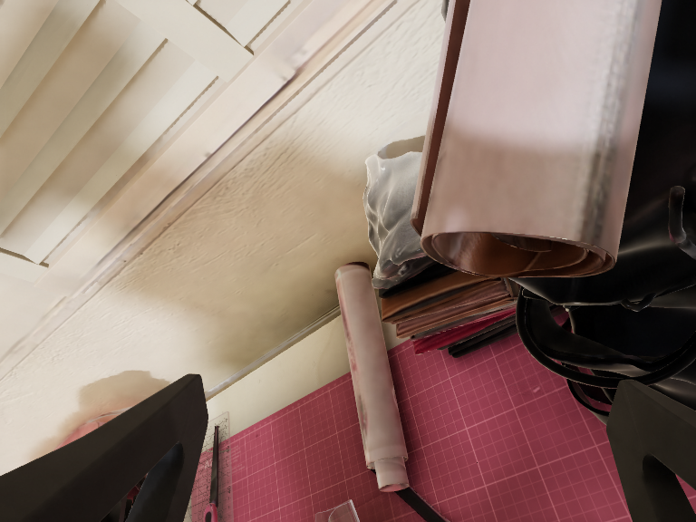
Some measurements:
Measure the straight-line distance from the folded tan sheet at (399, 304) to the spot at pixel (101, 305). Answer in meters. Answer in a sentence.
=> That's roughly 0.377 m.
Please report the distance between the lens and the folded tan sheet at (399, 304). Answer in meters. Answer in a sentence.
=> That's 0.434 m.
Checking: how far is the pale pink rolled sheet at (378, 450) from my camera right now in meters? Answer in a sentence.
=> I'd estimate 0.479 m.
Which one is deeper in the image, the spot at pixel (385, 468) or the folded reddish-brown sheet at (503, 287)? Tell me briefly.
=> The spot at pixel (385, 468).
